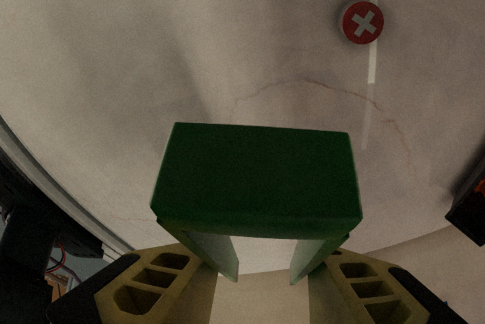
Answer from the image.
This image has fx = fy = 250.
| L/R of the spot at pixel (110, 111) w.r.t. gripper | left |
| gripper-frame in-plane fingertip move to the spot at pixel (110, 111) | 9.5 centimetres to the left / 4.6 centimetres up |
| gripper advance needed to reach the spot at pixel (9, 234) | 1.5 centimetres |
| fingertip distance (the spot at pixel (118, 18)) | 12.5 centimetres |
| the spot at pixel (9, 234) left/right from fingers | 25.2 centimetres to the left |
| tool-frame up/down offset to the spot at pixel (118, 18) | 9.7 centimetres up |
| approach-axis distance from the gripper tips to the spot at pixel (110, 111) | 5.3 centimetres |
